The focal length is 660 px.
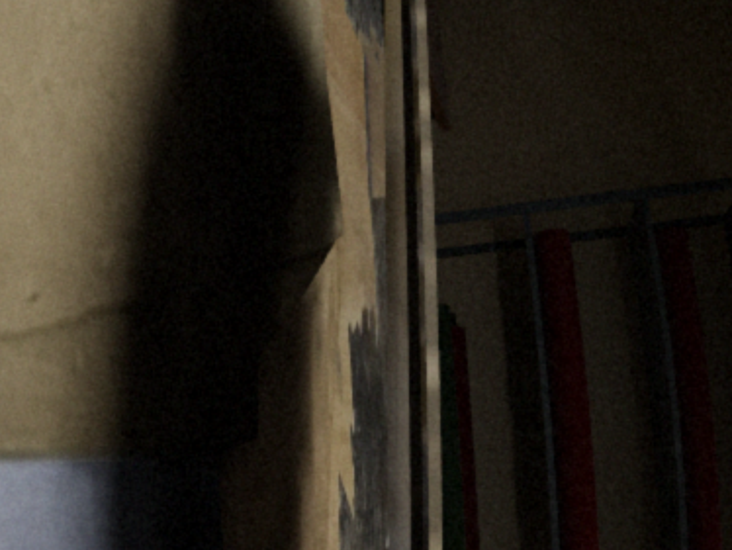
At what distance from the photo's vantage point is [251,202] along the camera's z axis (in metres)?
0.234

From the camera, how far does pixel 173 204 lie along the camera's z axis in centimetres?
18.2

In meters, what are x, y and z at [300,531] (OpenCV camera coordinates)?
(-0.029, 0.112, 0.271)

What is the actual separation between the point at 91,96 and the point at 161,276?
0.174 feet

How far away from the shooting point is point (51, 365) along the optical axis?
0.133 metres

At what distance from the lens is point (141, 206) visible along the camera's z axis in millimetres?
168

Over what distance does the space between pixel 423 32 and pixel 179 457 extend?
0.140 metres

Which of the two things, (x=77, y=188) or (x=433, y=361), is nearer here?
(x=433, y=361)

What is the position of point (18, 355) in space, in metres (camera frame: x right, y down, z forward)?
(-0.073, 0.017, 0.123)

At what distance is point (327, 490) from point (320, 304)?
0.309 feet

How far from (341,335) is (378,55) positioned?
30.1 centimetres

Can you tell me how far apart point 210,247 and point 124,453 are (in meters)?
0.073

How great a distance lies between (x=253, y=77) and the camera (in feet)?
0.804

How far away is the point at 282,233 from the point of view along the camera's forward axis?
0.861 ft

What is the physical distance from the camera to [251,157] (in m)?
0.237

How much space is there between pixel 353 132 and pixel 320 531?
265 mm

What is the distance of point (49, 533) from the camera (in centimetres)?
12.6

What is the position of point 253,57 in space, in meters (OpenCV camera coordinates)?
(-0.045, -0.085, 0.246)

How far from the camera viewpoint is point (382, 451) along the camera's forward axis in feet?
1.378
